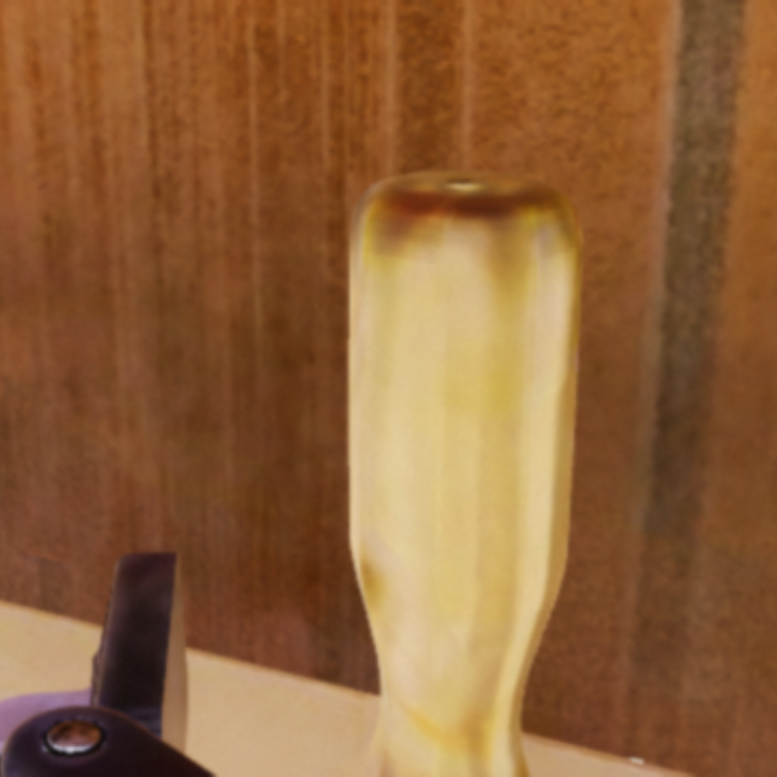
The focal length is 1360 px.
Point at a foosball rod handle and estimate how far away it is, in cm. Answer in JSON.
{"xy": [471, 594], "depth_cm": 20.8}
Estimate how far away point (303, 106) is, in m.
1.103
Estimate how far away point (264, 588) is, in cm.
125.7
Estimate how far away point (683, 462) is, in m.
1.039
